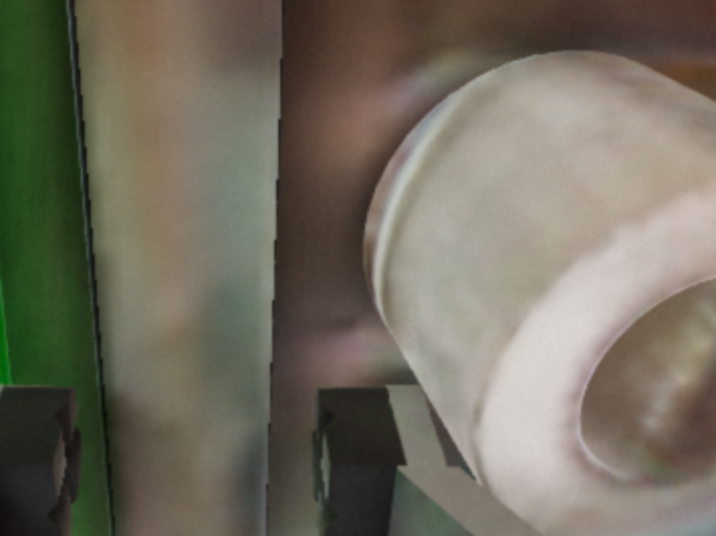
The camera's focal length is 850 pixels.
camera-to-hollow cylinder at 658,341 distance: 0.15 m.
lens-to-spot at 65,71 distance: 0.12 m.
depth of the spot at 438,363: 0.12 m.
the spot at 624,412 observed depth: 0.14 m.
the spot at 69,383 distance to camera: 0.15 m.
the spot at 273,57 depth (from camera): 0.10 m.
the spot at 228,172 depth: 0.11 m.
